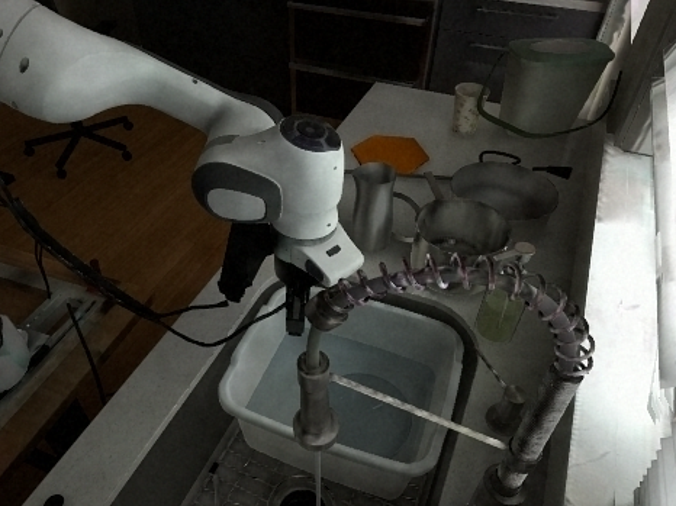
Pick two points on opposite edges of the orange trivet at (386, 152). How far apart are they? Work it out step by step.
Physical size ≈ 19.6 cm
Opposite edges: (351, 148), (429, 158)
Size in the image = √((429 - 351)² + (158 - 148)²) = 79 px
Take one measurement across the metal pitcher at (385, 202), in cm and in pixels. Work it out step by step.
Physical size ≈ 17.0 cm
Opposite edges: (385, 163), (385, 249)
Size in the image = 249 - 163 = 86 px
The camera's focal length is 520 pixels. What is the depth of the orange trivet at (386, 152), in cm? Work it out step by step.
Depth = focal length × physical size / size in the image = 520 × 19.6 / 79 = 129.0 cm
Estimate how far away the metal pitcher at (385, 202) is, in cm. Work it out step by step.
Depth = focal length × physical size / size in the image = 520 × 17.0 / 86 = 102.8 cm
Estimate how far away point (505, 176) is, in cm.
117.8
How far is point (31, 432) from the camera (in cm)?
95.4
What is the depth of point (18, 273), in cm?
122.0
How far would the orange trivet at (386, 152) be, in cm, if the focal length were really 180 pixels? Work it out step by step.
Depth = focal length × physical size / size in the image = 180 × 19.6 / 79 = 44.7 cm
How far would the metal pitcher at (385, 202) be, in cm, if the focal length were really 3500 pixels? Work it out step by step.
Depth = focal length × physical size / size in the image = 3500 × 17.0 / 86 = 691.9 cm
